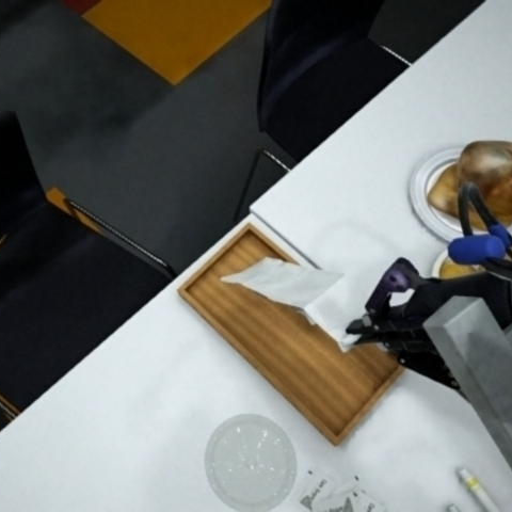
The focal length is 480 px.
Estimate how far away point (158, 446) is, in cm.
66.8
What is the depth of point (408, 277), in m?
0.416
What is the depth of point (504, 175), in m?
0.677
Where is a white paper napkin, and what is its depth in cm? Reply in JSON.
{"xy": [315, 293], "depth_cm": 53.2}
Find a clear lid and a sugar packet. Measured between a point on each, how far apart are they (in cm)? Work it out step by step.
Clear lid: pixel (238, 460), depth ≈ 61.6 cm
Sugar packet: pixel (314, 492), depth ≈ 62.4 cm
Gap in the image plane ≈ 11.0 cm
Depth gap = 62.4 - 61.6 = 0.8 cm
Straight-line distance = √(gap in the image plane² + depth gap²) = √(11.0² + 0.8²) = 11.0 cm
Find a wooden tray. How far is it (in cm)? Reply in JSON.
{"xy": [214, 259], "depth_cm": 74.3}
